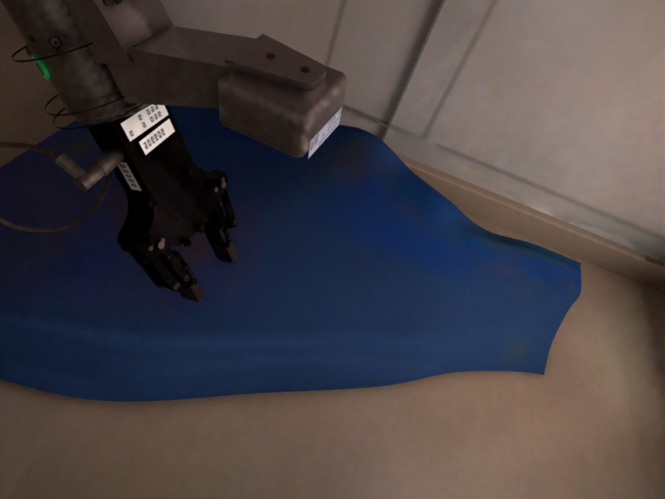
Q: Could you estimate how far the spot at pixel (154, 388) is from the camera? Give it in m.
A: 0.386
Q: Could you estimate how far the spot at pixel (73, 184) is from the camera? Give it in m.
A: 0.448
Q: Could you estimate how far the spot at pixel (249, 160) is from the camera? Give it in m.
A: 0.507
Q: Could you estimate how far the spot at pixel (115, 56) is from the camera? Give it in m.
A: 0.221
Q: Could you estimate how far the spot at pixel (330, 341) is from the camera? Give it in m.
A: 0.422
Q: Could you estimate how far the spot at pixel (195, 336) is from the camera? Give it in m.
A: 0.388
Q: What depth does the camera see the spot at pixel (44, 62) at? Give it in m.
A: 0.233
